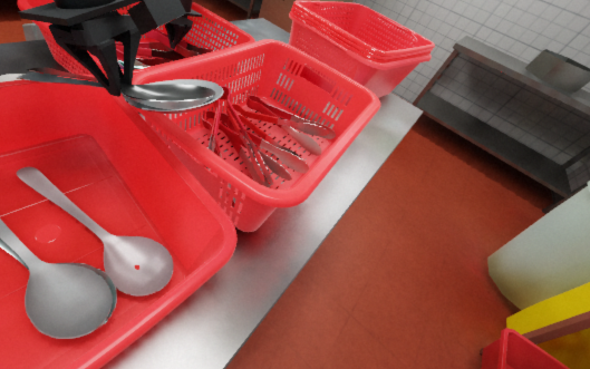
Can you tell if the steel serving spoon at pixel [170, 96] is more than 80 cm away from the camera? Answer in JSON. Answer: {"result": false}
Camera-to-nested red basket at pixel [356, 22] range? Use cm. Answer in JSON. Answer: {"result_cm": 109.1}
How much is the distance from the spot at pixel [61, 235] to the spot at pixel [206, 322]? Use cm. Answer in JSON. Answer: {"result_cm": 22.5}
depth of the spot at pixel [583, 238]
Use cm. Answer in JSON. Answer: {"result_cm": 151.1}
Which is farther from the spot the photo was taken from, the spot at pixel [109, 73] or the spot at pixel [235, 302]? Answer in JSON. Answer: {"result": "spot at pixel [235, 302]"}
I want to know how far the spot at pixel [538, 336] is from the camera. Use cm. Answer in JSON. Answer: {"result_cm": 133.4}
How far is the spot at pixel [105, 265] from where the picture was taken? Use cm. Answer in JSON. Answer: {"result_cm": 33.6}
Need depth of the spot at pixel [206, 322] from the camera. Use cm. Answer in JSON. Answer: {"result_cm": 36.6}
